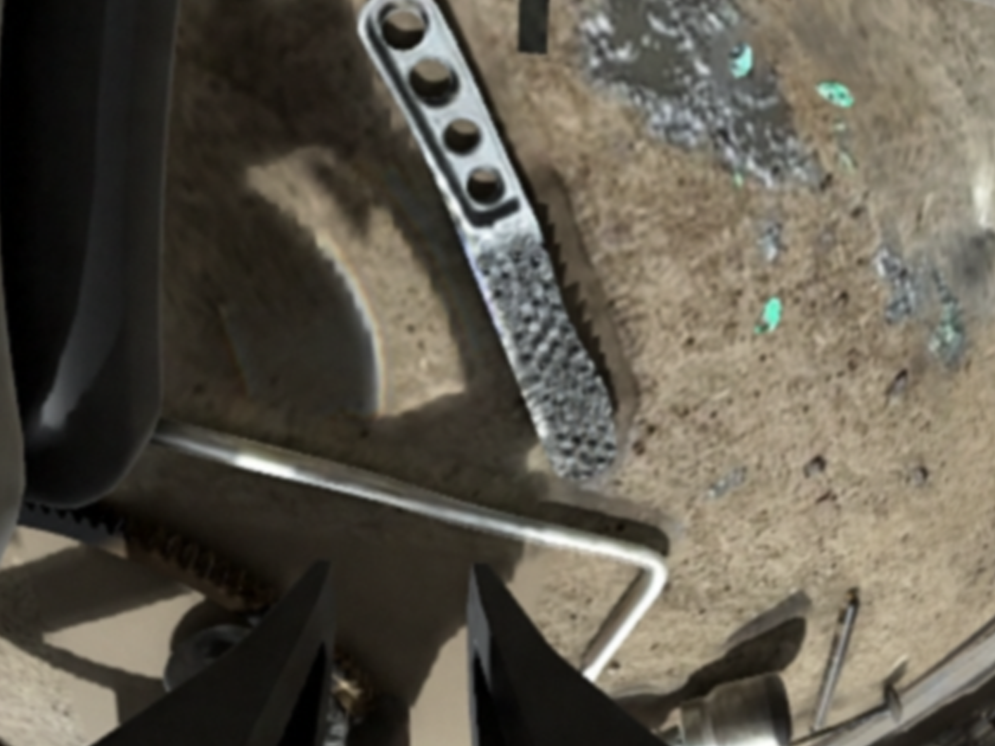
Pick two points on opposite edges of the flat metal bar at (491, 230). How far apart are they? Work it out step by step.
Physical size: about 2.9 cm
Endpoints: (462, 244), (532, 213)
Size in the image = sqrt((532 - 462)^2 + (244 - 213)^2) = 77 px
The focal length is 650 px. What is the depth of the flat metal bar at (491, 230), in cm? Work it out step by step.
Distance = focal length * physical size / size in the image = 650 * 2.9 / 77 = 24.5 cm
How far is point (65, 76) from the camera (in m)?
0.11
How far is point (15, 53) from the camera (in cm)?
10.3
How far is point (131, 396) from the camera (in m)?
0.17
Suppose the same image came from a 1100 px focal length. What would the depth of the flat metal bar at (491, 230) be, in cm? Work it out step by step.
Distance = focal length * physical size / size in the image = 1100 * 2.9 / 77 = 41.4 cm
